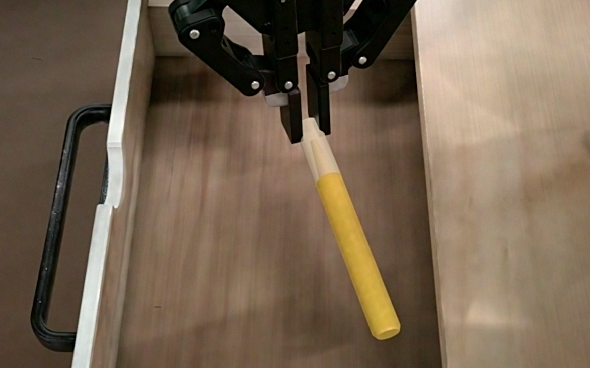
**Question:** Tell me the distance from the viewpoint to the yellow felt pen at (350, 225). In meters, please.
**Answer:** About 0.482 m from the camera.

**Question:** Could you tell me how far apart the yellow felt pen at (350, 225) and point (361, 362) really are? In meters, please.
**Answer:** They're about 0.087 m apart.

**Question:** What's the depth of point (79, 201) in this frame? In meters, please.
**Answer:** It's 0.728 m away.

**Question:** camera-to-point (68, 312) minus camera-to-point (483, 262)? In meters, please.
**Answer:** 0.211 m farther.

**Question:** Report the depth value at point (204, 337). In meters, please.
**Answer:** 0.525 m, roughly.

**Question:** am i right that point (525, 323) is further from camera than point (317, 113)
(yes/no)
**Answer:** No

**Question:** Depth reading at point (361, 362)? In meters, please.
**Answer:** Maybe 0.518 m.

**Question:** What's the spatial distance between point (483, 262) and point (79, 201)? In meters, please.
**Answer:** Around 0.375 m.

